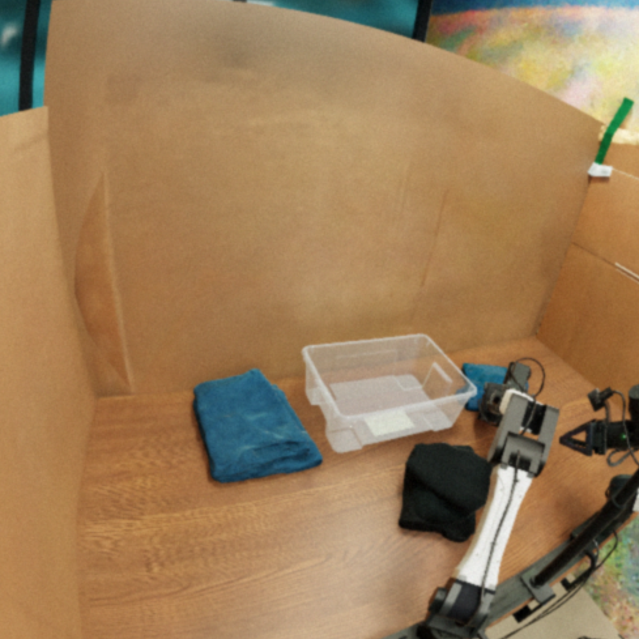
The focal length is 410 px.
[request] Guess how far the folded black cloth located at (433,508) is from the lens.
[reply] 724 mm
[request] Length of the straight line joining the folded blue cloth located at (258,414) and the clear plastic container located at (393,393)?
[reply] 399 mm
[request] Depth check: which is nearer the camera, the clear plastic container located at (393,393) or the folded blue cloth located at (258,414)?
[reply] The folded blue cloth
